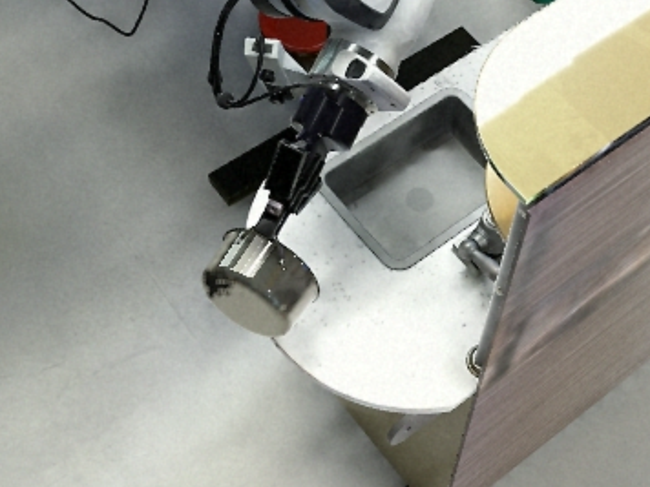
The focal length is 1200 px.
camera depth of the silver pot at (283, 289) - 1.33 meters
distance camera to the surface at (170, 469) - 1.96 meters
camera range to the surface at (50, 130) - 2.27 meters
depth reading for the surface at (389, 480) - 1.95 meters
